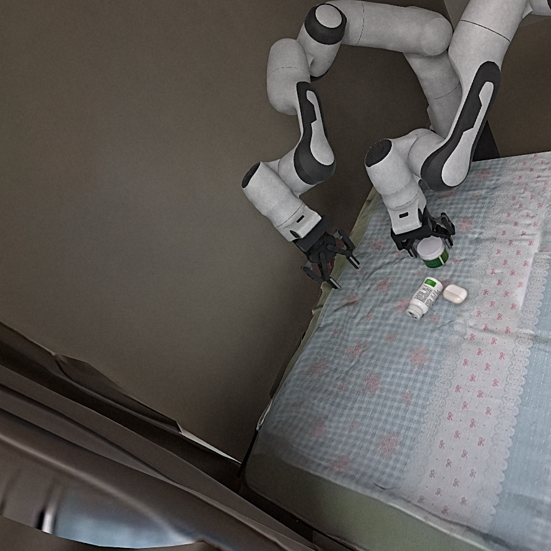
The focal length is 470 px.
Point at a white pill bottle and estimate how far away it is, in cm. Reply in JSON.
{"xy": [423, 299], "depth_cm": 111.1}
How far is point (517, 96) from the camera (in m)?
2.361
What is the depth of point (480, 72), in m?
0.894
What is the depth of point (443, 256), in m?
1.191
